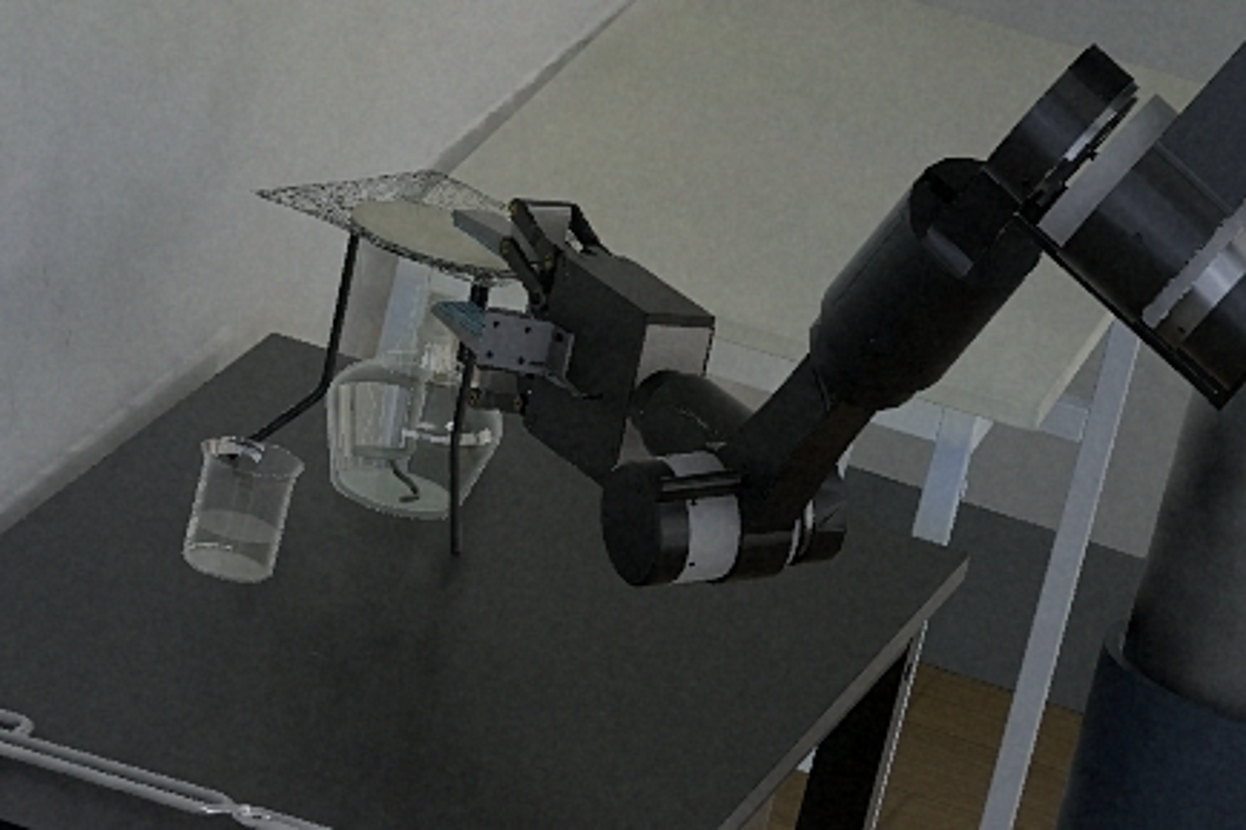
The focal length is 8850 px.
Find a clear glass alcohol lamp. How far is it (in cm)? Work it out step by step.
Pixel: (374, 409)
Edge pixels: (380, 510), (397, 362)
Size in pixels = √((397 − 380)² + (510 − 362)²) = 149 px
Actual size ≈ 7.7 cm
Distance from the camera = focal length × actual size / size in pixels = 8850 × 7.7 / 149 = 457.3 cm
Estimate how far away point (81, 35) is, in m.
4.362
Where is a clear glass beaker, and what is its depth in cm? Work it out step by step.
Pixel: (239, 547)
Edge pixels: (195, 501), (284, 517)
Size in pixels = √((284 − 195)² + (517 − 501)²) = 90 px
Actual size ≈ 4.5 cm
Distance from the camera = focal length × actual size / size in pixels = 8850 × 4.5 / 90 = 442.5 cm
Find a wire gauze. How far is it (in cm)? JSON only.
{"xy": [411, 228], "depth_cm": 456.8}
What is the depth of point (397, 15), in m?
5.032
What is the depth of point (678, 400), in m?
4.267
